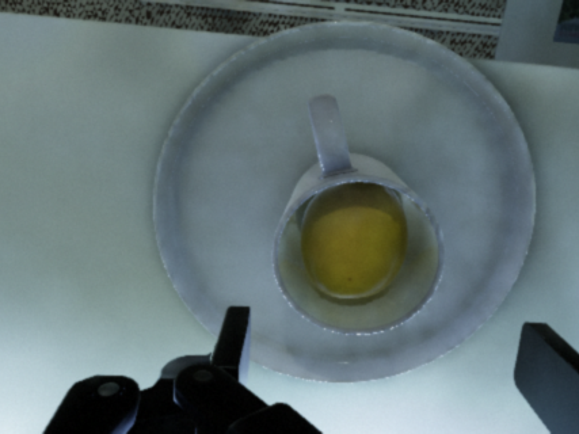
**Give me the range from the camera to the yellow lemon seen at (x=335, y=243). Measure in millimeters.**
Approx. 275 mm.

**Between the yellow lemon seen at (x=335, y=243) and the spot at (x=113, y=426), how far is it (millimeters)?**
Approx. 193 mm.

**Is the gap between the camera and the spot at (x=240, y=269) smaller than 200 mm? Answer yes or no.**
No.

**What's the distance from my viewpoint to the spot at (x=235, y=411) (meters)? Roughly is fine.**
Approx. 0.10 m.

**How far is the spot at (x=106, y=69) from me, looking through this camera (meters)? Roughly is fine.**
Approx. 0.35 m.

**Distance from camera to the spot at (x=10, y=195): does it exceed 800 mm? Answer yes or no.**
No.

